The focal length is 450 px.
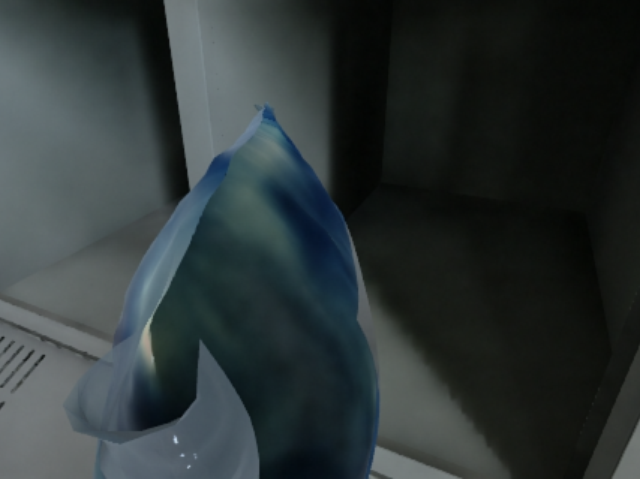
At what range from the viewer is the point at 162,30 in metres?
0.474

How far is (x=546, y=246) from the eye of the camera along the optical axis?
1.473 ft

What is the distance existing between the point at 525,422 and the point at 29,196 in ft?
1.327

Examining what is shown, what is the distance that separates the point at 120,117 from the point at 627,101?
1.597ft

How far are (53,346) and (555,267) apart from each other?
1.362 ft

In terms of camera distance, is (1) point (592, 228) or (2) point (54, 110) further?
(1) point (592, 228)

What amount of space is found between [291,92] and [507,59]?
0.943 feet

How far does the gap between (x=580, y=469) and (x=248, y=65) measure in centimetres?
26.8

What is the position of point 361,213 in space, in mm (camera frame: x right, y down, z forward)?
(47, -30, 515)

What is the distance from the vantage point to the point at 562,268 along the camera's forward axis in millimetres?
411

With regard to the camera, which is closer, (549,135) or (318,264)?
(318,264)

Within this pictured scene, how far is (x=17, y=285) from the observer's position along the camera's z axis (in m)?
0.372

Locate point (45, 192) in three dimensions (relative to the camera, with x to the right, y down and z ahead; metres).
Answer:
(-0.241, -0.042, 0.384)

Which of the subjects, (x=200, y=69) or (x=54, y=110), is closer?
(x=200, y=69)

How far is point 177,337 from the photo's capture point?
21 mm

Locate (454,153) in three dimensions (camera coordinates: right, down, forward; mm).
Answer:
(163, -104, 553)

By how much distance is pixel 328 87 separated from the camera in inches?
15.24

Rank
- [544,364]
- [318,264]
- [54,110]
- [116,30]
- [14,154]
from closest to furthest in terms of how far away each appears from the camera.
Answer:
[318,264], [544,364], [14,154], [54,110], [116,30]

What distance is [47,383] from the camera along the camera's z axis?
28.8 centimetres

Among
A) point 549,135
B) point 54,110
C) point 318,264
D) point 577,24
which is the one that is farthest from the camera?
point 549,135

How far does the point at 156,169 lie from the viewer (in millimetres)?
506

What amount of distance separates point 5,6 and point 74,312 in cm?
23.6

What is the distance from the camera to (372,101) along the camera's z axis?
506 millimetres
